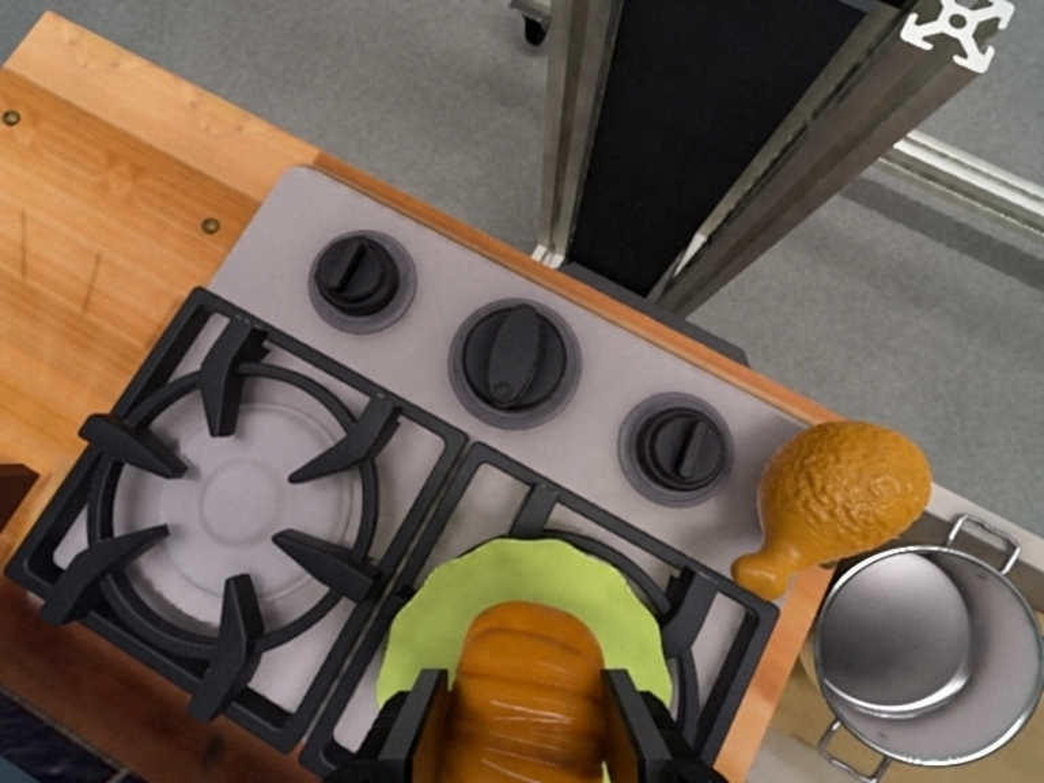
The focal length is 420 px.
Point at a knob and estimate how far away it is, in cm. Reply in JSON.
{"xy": [345, 269], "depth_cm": 18.5}
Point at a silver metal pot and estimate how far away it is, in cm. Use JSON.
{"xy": [950, 693], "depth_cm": 23.2}
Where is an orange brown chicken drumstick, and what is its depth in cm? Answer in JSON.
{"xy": [846, 475], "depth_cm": 15.1}
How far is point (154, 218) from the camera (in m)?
0.228
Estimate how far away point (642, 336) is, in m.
0.216
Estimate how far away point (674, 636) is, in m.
0.164
